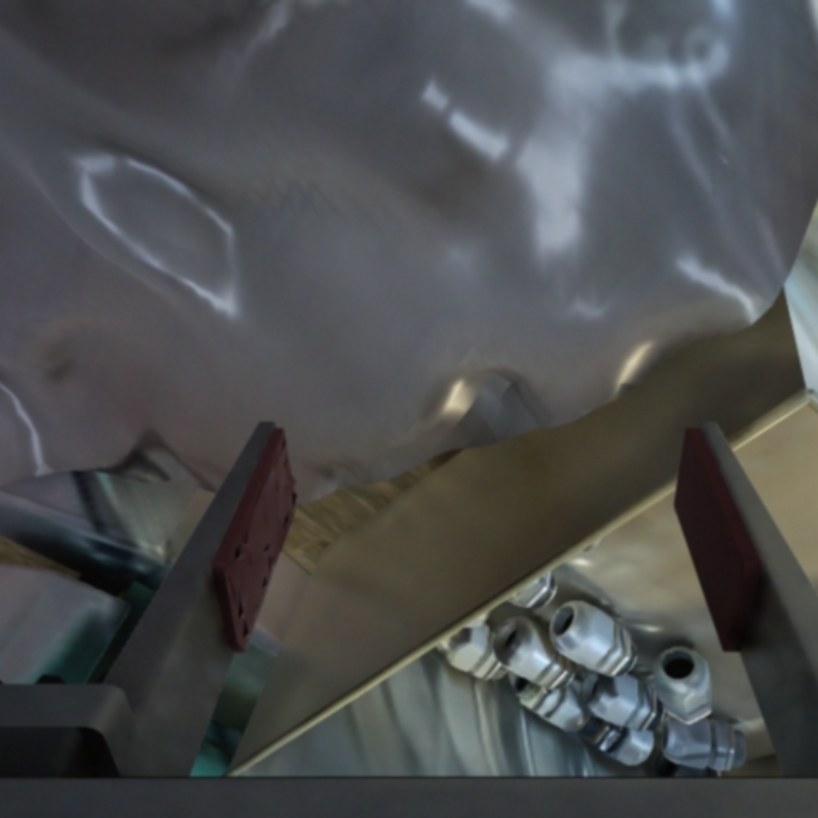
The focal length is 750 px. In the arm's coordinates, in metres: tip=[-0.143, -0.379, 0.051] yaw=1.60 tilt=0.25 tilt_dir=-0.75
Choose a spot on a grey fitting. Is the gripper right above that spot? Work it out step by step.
Grey fitting: at (692, 675)
Where the gripper would land: (536, 267)
Gap right in the image ~ 0.090 m
Gap up in the image ~ -0.252 m
Image right, in the arm's axes = (cos(yaw), sin(yaw)) = (cos(1.60), sin(1.60)) = (-0.029, 1.000)
Image up, in the arm's axes = (-sin(yaw), cos(yaw)) = (-1.000, -0.029)
Move = gap right * image right + gap up * image up = 0.090 * (-0.029, 1.000) + (-0.252) * (-1.000, -0.029) = (0.249, 0.097) m
Target = tip + move = (-0.143, -0.379) + (0.249, 0.097) = (0.106, -0.282) m
Distance to move = sqrt(0.249**2 + 0.097**2) = 0.267 m
Lined up (within 0.02 m)? 0.267 >= 0.02, so no
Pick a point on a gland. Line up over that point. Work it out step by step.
Gland: at (546, 668)
Where the gripper would land: (536, 267)
Gap right in the image ~ 0.012 m
Gap up in the image ~ -0.265 m
Image right, in the arm's axes = (cos(yaw), sin(yaw)) = (cos(1.60), sin(1.60)) = (-0.029, 1.000)
Image up, in the arm's axes = (-sin(yaw), cos(yaw)) = (-1.000, -0.029)
Move = gap right * image right + gap up * image up = 0.012 * (-0.029, 1.000) + (-0.265) * (-1.000, -0.029) = (0.265, 0.020) m
Target = tip + move = (-0.143, -0.379) + (0.265, 0.020) = (0.122, -0.359) m
Distance to move = sqrt(0.265**2 + 0.020**2) = 0.266 m
Already lined up (within 0.02 m)? 0.266 >= 0.02, so no
